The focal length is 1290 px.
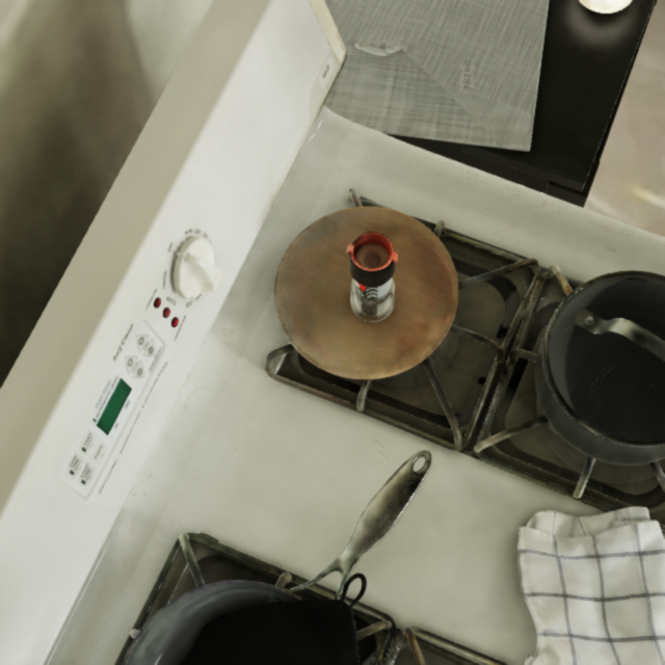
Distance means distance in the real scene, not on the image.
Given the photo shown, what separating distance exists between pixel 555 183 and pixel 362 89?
26.2 cm

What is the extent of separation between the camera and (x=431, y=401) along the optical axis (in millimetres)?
1284

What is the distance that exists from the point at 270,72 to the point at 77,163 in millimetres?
343

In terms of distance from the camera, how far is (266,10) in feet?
3.63

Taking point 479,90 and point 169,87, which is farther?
point 479,90

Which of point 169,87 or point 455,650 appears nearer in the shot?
point 169,87

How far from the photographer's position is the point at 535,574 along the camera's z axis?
1163 millimetres

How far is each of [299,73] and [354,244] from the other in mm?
170

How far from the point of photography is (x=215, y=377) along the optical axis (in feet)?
4.17

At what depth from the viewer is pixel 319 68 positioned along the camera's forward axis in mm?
1208

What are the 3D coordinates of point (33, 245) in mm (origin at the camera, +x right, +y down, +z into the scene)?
(-316, -92, 1359)

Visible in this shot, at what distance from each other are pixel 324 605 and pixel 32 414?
0.987 ft

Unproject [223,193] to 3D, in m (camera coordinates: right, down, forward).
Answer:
(-0.094, -0.120, 1.113)

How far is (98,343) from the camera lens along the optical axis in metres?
1.00

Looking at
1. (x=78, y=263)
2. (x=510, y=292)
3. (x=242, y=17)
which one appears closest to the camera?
(x=78, y=263)

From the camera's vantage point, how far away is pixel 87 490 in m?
1.04

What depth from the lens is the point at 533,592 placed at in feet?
3.78

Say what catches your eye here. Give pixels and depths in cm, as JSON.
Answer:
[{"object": "oven knob", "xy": [193, 270], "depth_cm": 107.1}, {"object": "frying pan", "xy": [376, 519], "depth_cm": 110.8}, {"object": "burner grate", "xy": [418, 655], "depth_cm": 113.6}, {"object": "dark saucepan", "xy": [551, 409], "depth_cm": 116.3}]
